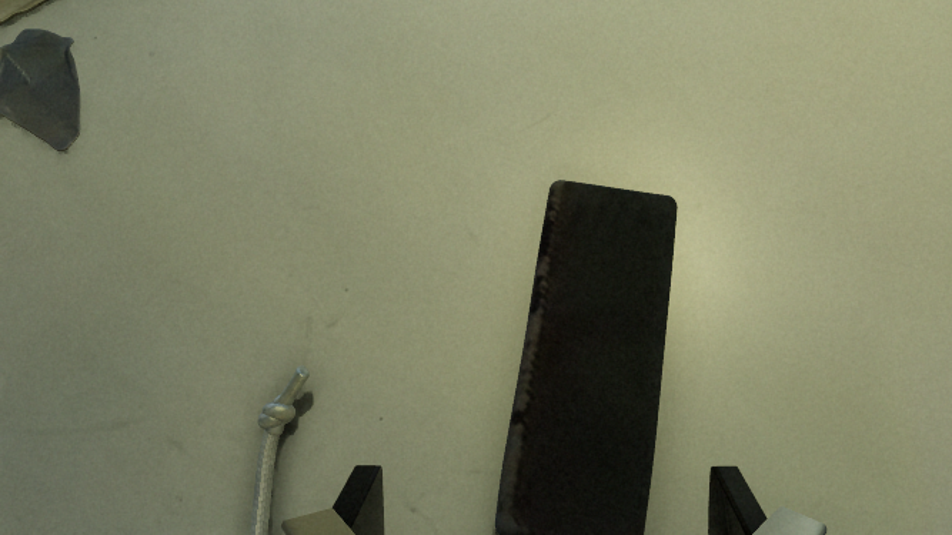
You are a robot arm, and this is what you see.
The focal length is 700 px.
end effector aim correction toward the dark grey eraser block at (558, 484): 0.4 centimetres right, 1.6 centimetres down
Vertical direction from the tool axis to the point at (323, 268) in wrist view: Up
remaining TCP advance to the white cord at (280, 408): 5.3 centimetres
